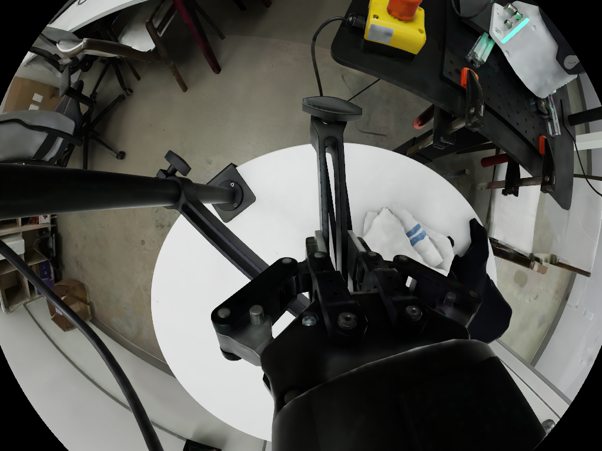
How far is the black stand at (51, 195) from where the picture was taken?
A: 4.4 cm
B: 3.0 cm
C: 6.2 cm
C
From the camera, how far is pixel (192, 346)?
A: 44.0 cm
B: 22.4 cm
A
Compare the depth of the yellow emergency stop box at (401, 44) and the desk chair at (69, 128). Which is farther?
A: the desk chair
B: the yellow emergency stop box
A
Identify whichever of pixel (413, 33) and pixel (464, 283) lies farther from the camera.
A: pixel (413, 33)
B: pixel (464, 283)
B
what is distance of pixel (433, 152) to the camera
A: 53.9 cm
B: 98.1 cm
A
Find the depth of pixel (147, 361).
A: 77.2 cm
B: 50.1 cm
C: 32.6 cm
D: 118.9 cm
D
